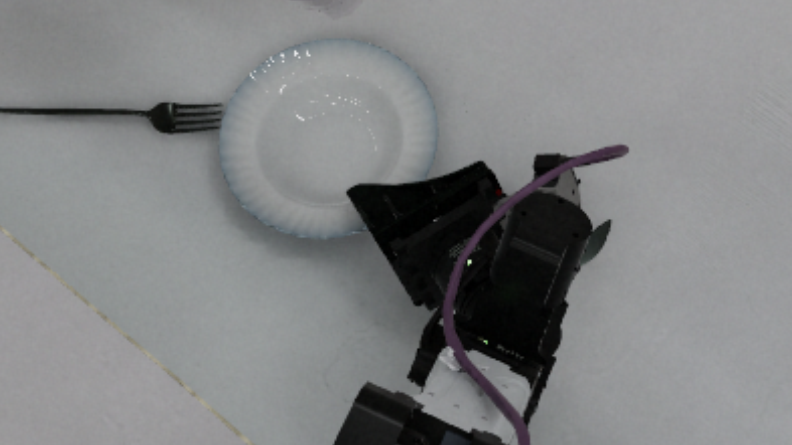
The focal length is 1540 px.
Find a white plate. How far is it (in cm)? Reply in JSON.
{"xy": [293, 121], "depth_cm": 130.2}
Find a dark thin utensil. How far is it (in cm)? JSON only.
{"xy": [164, 111], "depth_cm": 130.9}
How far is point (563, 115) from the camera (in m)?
1.32
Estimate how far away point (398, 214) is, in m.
1.15
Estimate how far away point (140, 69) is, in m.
1.33
